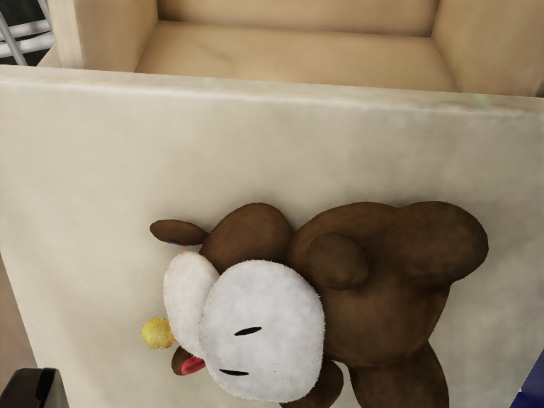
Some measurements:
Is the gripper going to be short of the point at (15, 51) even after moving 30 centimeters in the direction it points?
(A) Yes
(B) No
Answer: (B)
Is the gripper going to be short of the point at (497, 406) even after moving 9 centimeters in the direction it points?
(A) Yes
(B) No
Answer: (B)
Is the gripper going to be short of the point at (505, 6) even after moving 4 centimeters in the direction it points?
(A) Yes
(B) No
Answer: (A)
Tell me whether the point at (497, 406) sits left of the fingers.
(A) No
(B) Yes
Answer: (A)
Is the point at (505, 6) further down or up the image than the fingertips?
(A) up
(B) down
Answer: (A)
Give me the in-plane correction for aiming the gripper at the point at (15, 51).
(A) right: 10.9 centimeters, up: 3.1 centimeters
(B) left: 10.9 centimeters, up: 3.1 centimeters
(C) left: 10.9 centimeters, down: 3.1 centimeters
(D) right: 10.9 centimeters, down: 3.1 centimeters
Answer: (B)
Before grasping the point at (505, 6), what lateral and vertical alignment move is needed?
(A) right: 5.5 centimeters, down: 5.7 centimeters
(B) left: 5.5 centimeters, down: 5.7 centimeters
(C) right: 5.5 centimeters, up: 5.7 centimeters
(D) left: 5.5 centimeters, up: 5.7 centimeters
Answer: (C)
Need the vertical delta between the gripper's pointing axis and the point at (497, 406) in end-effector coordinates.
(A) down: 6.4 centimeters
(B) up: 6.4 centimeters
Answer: (A)
